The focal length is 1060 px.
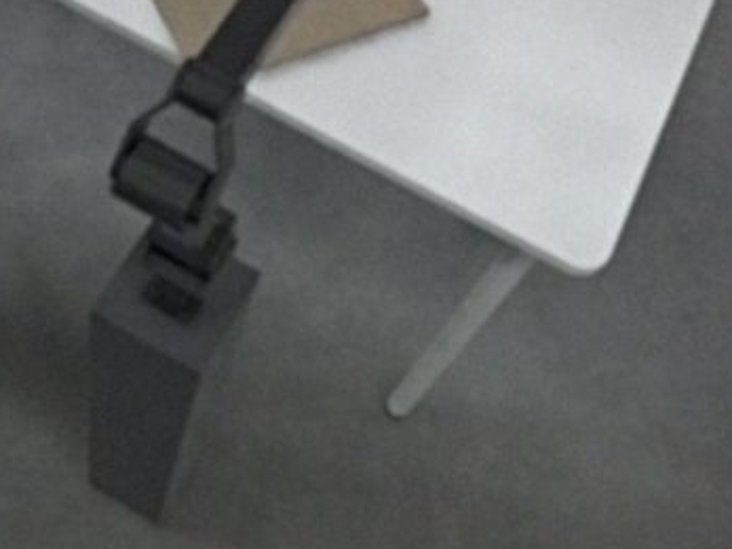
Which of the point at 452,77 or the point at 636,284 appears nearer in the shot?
the point at 452,77

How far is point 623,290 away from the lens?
7.395ft

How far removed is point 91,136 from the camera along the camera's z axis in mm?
2119

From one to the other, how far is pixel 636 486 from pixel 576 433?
138mm

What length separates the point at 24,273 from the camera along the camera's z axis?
1961mm

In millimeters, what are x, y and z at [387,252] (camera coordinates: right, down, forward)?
(41, -46, 2163)

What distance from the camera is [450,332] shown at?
166.3 cm

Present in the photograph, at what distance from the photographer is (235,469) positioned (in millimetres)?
1902

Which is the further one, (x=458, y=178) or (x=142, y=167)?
(x=458, y=178)

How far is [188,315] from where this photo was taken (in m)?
1.150

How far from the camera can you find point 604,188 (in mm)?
1353

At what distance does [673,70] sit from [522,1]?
222 millimetres

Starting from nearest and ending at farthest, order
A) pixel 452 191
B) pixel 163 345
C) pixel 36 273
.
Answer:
1. pixel 163 345
2. pixel 452 191
3. pixel 36 273

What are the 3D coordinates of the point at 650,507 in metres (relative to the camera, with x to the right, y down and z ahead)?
(0.518, 0.425, 2.062)

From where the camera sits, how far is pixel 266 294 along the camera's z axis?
6.762ft

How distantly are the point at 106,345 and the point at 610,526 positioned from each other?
1167 millimetres

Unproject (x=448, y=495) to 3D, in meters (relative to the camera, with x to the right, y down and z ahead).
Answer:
(0.144, 0.395, 1.978)

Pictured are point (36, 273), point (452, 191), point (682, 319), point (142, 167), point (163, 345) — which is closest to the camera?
point (142, 167)

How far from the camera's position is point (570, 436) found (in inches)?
82.11

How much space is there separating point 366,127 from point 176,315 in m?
0.350

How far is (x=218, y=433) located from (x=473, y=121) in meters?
0.847

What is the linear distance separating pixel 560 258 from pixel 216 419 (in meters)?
0.857

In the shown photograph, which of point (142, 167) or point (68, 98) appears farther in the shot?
point (68, 98)
